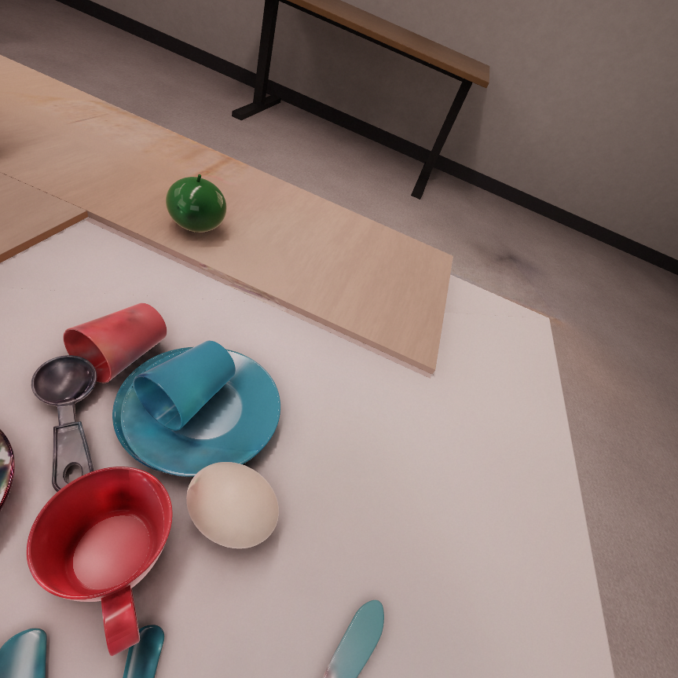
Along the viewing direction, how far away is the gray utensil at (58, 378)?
~265 mm
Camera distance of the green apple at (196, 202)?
~368 mm
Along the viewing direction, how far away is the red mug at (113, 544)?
~214 mm
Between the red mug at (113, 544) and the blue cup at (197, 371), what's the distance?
~102 mm
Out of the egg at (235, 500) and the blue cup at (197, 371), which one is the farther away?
the blue cup
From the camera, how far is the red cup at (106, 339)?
~255 mm
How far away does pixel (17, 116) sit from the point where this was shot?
~456 mm
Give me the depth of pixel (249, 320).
~354 mm
